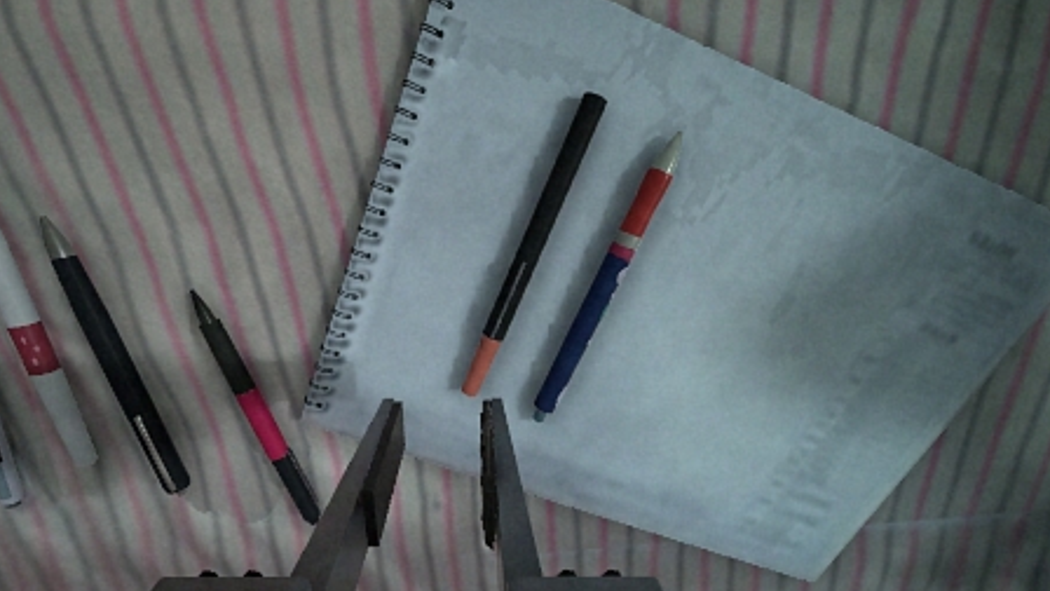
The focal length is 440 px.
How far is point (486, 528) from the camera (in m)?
0.12
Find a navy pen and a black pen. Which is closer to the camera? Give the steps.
Navy pen: pixel (629, 247), depth ≈ 18.1 cm
Black pen: pixel (106, 345), depth ≈ 20.2 cm
Comparison: 18.1 < 20.2
Closer: navy pen
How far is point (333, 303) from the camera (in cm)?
20.8
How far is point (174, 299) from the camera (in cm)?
20.6
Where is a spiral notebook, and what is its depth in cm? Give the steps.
Location: (924, 268)
Endpoints: (377, 174), (937, 438)
Size in pixels = √((937 - 377)² + (438 - 174)²) = 619 px
True size ≈ 30.1 cm
Depth = focal length × true size / size in pixels = 440 × 30.1 / 619 = 21.4 cm
